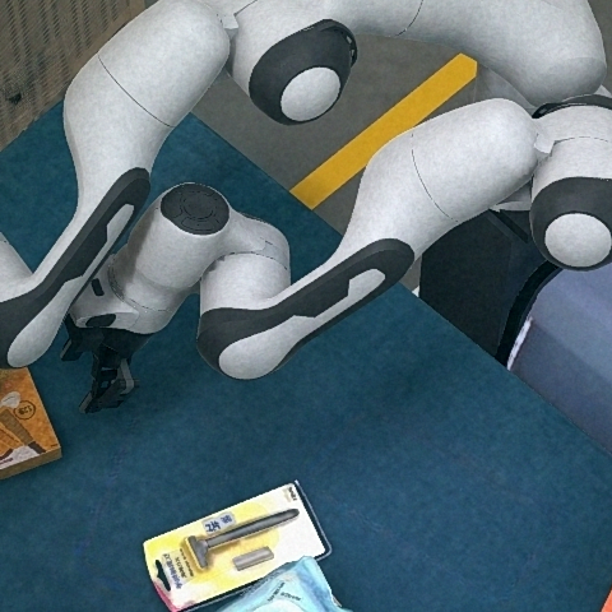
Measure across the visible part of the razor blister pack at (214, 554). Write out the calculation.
True span ≈ 18.8 cm
Opposite edges: (152, 580), (308, 517)
Apparent span = sqrt((308 - 152)^2 + (580 - 517)^2) = 168 px
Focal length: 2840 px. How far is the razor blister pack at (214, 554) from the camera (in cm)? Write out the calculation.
Distance from the camera = focal length * true span / apparent span = 2840 * 18.8 / 168 = 317.8 cm
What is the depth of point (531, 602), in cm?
315.0
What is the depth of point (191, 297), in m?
3.317
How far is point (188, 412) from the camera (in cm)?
324.6
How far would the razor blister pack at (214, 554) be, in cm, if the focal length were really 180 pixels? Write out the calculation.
Distance from the camera = focal length * true span / apparent span = 180 * 18.8 / 168 = 20.1 cm
